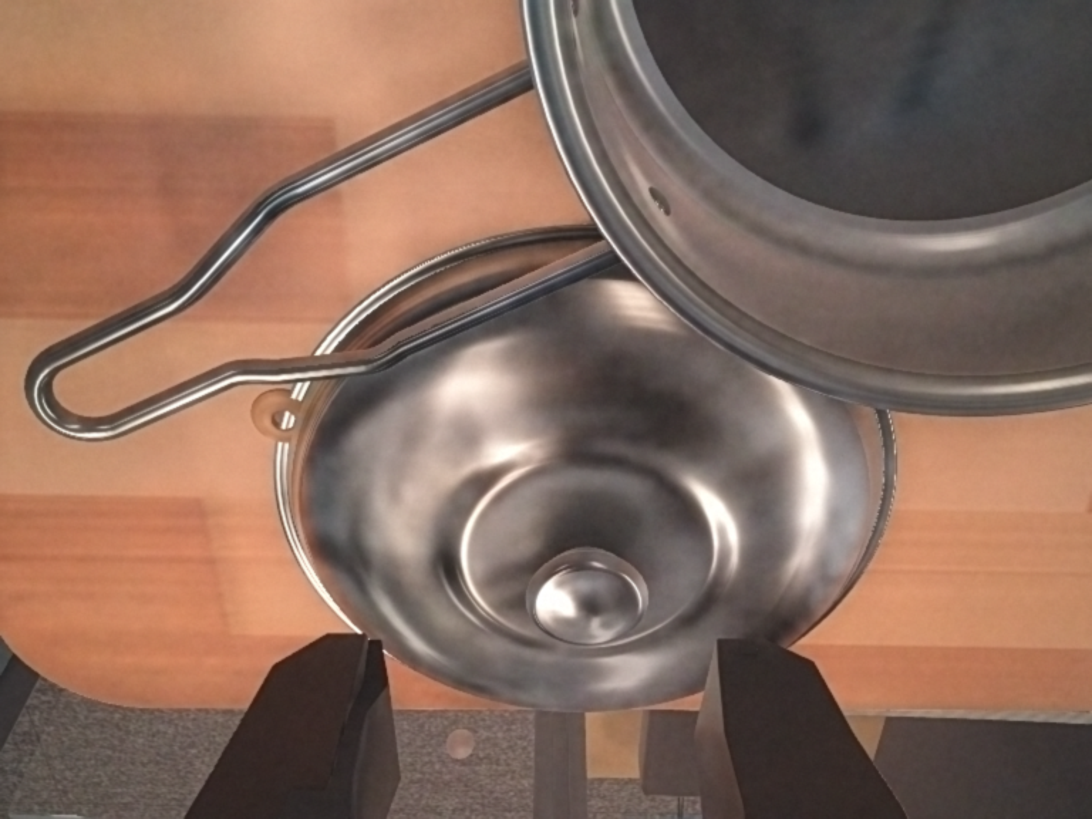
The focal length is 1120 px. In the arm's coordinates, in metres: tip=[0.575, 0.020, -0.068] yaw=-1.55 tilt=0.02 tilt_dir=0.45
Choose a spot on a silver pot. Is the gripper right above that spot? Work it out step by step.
Silver pot: pixel (697, 140)
Where the gripper would land: (548, 611)
Gap right in the image ~ 0.018 m
Gap up in the image ~ 0.058 m
Image right, in the arm's axes = (cos(yaw), sin(yaw)) = (cos(-1.55), sin(-1.55)) = (0.021, -1.000)
Image up, in the arm's axes = (-sin(yaw), cos(yaw)) = (1.000, 0.021)
Move = gap right * image right + gap up * image up = 0.018 * (0.021, -1.000) + 0.058 * (1.000, 0.021) = (0.058, -0.017) m
Target = tip + move = (0.575, 0.020) + (0.058, -0.017) = (0.633, 0.003) m
Length of the move = sqrt(0.058**2 + (-0.017)**2) = 0.060 m
Lined up (within 0.02 m)? 0.060 >= 0.02, so no
